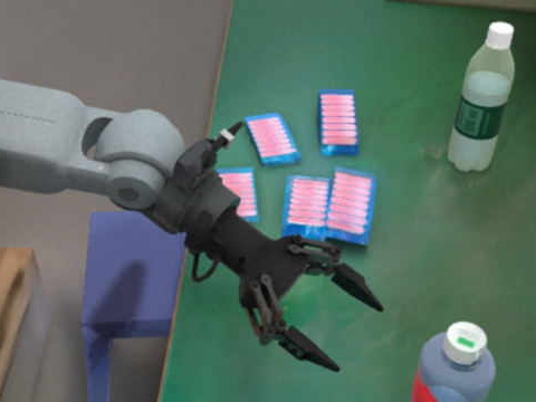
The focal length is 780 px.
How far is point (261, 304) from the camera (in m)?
0.733
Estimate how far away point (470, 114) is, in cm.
108.9
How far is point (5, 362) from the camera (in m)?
1.616
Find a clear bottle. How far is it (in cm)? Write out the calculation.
Position in the image: (491, 74)
Edges: (459, 100), (504, 111)
Size in the image = sqrt((504 - 459)^2 + (111 - 100)^2) = 46 px
Physical size ≈ 6.3 cm
Distance from the camera = focal length * physical size / size in the image = 780 * 6.3 / 46 = 106.8 cm
